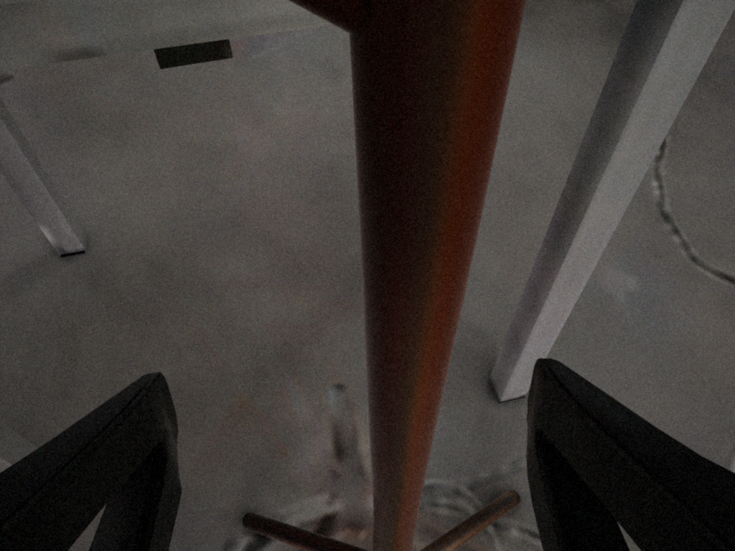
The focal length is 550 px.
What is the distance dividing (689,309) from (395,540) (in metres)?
0.86

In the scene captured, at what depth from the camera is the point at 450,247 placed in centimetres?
13.9

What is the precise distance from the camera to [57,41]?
0.34 metres

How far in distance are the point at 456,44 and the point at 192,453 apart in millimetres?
888

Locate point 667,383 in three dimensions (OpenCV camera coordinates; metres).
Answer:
(0.508, 0.183, 0.933)

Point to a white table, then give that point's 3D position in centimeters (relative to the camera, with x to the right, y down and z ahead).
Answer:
(625,109), at (21.3, -13.7, 45.4)

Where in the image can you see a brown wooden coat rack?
[442,83]

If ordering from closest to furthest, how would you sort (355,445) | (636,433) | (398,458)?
(636,433), (398,458), (355,445)

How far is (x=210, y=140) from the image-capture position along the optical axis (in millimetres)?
1338

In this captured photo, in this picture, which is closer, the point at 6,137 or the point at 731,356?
the point at 6,137

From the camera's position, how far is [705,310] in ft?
3.36

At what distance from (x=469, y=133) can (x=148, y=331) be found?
1.00 meters

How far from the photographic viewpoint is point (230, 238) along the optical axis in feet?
3.75

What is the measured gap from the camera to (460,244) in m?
0.14

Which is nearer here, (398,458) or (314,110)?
(398,458)

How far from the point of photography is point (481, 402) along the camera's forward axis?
91.6 centimetres

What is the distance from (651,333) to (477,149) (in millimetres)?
1013

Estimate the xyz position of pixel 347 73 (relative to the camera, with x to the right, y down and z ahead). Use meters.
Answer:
(-0.054, -0.553, 1.507)

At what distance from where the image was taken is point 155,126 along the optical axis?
1.37 meters
